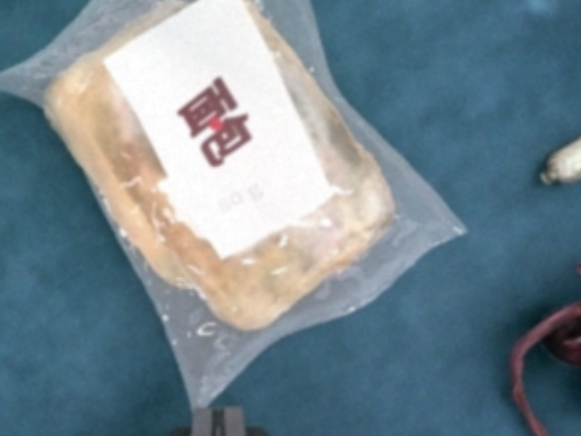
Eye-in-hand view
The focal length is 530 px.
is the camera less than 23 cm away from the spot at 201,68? yes
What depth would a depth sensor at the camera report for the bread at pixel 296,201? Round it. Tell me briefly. Looks like 16 cm.
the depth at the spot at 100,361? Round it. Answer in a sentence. That's 20 cm.
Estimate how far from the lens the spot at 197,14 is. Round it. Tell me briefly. Depth: 15 cm.
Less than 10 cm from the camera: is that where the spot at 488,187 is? no
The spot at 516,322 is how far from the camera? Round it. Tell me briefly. Somewhere near 22 cm.
